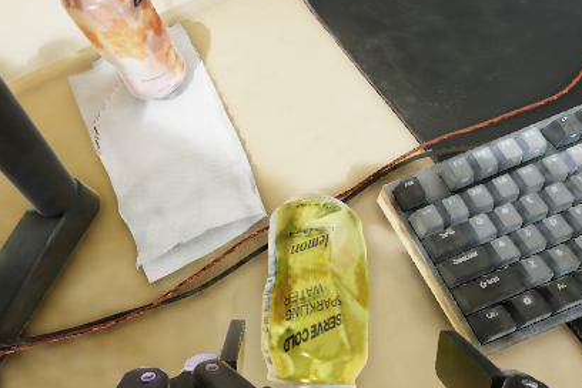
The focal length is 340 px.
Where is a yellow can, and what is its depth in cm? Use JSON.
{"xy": [330, 317], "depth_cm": 19.4}
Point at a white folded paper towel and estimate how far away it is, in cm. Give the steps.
Pixel: (203, 174)
Endpoints: (110, 175), (231, 122)
Size in the image = √((231 - 110)² + (175 - 122)²) = 132 px
Physical size ≈ 12.7 cm
Distance = focal length × physical size / size in the image = 340 × 12.7 / 132 = 32.7 cm
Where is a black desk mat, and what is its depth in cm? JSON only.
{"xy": [448, 70], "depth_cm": 32.9}
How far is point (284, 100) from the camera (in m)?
0.349
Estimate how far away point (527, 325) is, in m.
0.221
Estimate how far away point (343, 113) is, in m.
0.331
